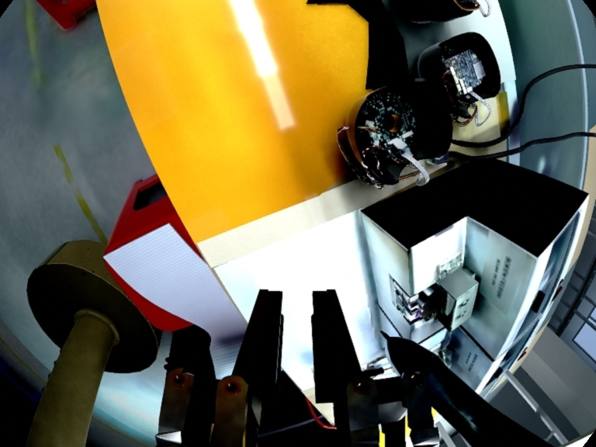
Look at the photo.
distance camera to the boxy machine at (471, 261)	17.4cm
the spot at pixel (327, 210) camera range	22.4cm
Euclidean distance the spot at pixel (459, 64) to the spot at pixel (360, 165)	14.0cm
the spot at pixel (237, 365) depth estimate	8.3cm
